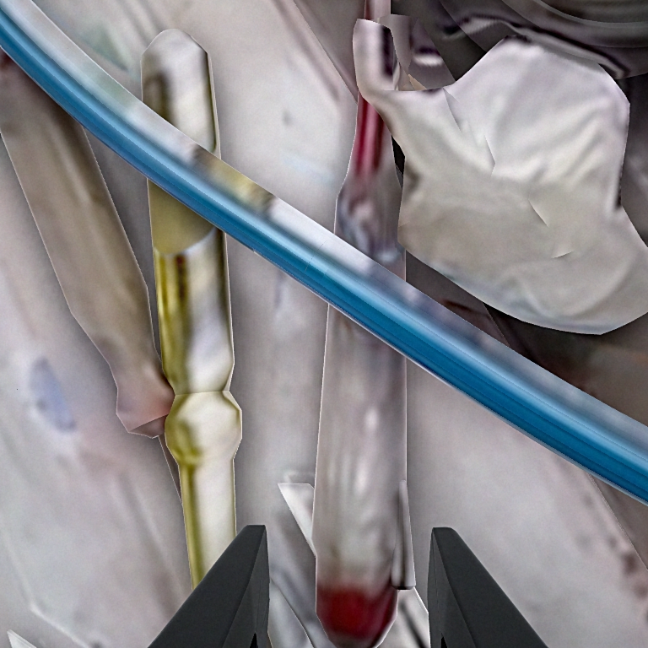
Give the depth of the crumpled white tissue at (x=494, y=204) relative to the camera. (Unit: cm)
Somewhere near 12.4 cm.
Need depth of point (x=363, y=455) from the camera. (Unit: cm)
The depth is 12.3 cm.
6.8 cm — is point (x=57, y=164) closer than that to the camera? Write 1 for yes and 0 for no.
0
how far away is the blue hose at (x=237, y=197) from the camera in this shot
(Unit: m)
It's about 0.123 m away.
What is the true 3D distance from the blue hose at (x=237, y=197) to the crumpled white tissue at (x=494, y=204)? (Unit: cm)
I get 4.4 cm.
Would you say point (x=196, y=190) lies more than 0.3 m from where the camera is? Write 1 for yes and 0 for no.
0
